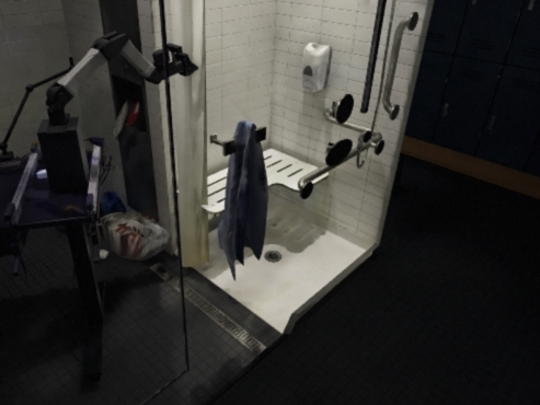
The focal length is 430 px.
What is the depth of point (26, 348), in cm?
220.0
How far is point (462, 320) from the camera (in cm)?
240.1
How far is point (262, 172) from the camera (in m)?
1.69
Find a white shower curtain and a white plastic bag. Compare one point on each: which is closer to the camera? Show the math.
White shower curtain: at (190, 90), depth ≈ 212.4 cm
White plastic bag: at (123, 240), depth ≈ 268.2 cm
Comparison: 212.4 < 268.2
Closer: white shower curtain
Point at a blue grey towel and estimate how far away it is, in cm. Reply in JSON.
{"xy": [246, 189], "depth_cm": 172.6}
